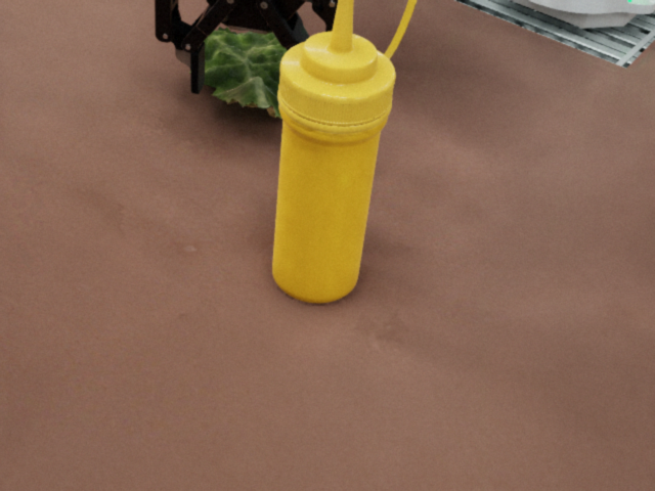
Operator: Relative to pixel (x=344, y=376), how far back does pixel (x=434, y=191) sit? I need it in millimetres.
Robot: ~149 millimetres.
Operator: From the viewpoint of this shot, is the yellow sauce bottle at pixel (x=340, y=199) under 850 millimetres away? Yes or no?
Robot: Yes.
Operator: Where along the depth axis is pixel (x=540, y=191), counting from the camera? I need it in millimetres.
Robot: ~743 millimetres.
Operator: Distance of pixel (x=368, y=333) from the lens? I need it in millimetres.
Robot: ~611 millimetres.
Operator: Is the gap between the camera and pixel (x=438, y=216) smaller than 400 millimetres? Yes or no?
Robot: No.
